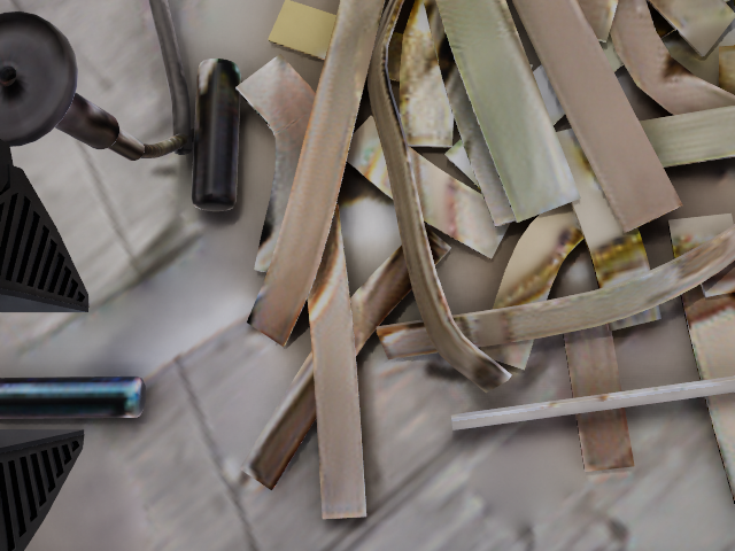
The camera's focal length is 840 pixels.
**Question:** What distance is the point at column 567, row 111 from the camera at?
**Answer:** 238 mm

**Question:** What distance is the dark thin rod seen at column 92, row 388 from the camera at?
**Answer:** 233 mm

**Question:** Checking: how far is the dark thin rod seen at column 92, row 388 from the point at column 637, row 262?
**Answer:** 154 mm

